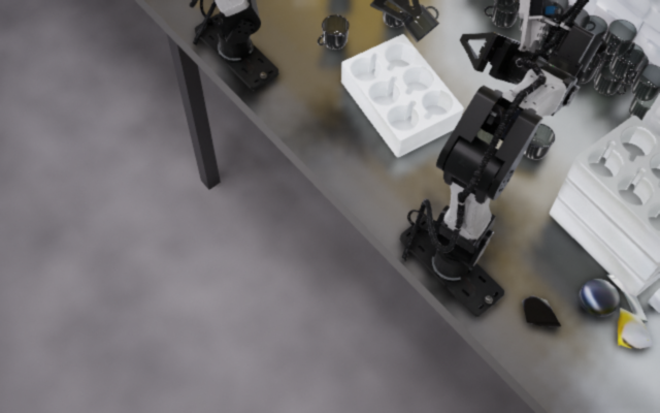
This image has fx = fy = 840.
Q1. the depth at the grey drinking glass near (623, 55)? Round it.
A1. 1.6 m

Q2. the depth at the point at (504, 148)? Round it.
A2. 1.1 m

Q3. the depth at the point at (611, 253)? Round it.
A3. 1.4 m

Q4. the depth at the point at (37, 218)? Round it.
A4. 2.3 m

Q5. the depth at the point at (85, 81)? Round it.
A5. 2.6 m

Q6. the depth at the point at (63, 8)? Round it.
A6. 2.7 m

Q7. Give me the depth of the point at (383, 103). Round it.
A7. 1.6 m

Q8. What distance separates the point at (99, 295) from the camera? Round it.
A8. 2.2 m

